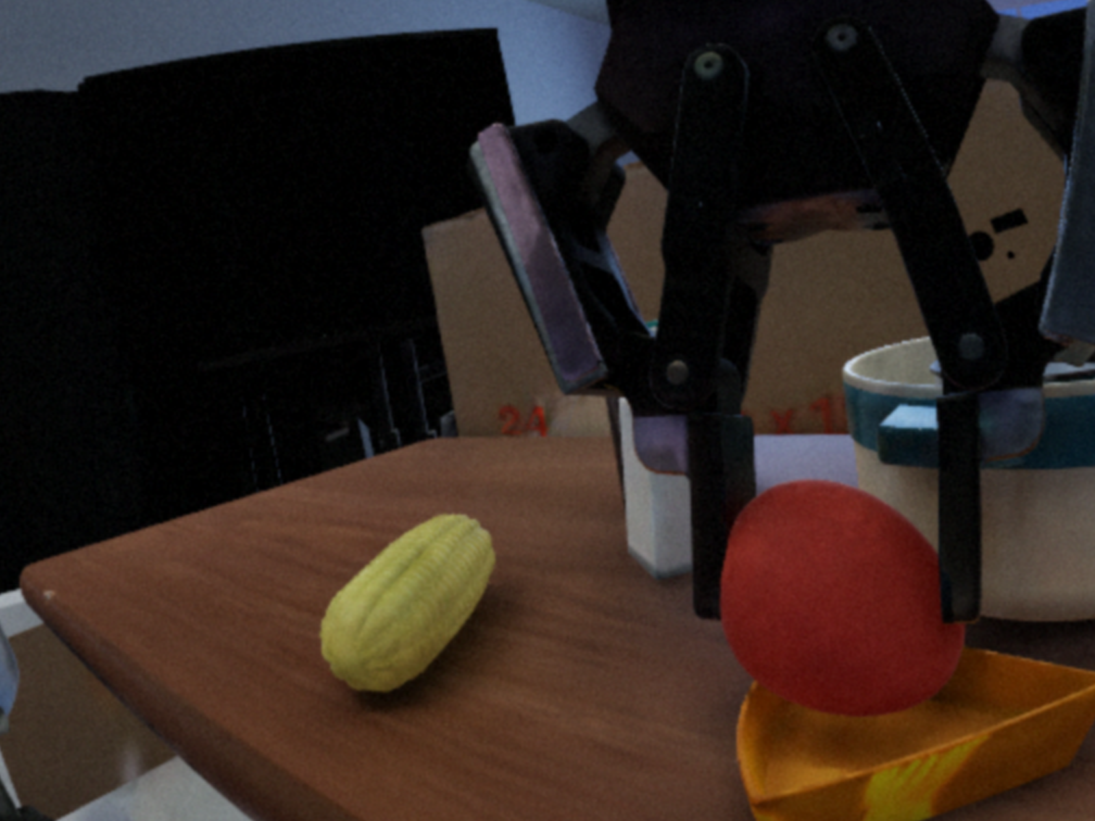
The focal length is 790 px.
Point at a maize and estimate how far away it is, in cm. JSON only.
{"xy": [396, 609], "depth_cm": 20.0}
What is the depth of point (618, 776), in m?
0.148
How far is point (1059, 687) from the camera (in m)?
0.108
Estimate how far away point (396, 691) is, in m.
0.207
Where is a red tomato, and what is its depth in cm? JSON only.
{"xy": [861, 594], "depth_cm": 11.3}
